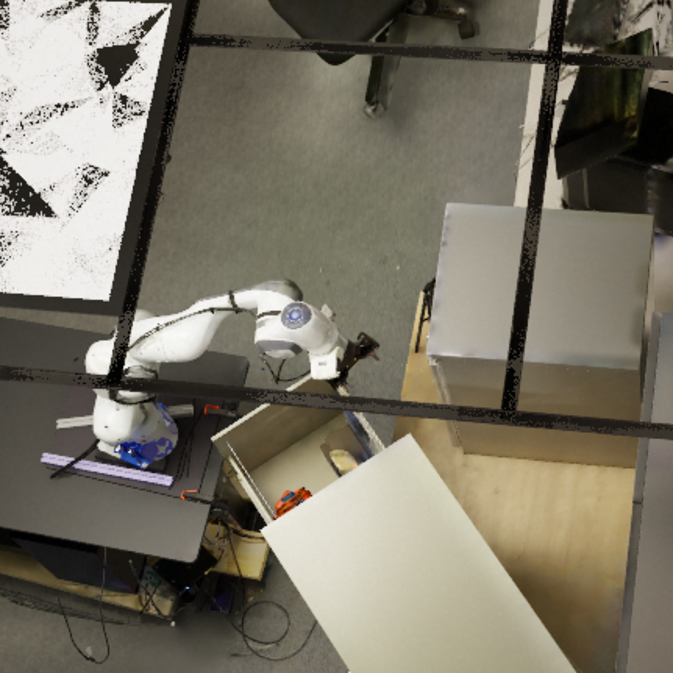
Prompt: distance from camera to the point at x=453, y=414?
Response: 2.7 m or so.

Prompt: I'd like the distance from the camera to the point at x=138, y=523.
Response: Maybe 4.9 m.

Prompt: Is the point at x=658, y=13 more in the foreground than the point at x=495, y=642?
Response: no

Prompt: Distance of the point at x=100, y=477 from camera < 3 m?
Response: no

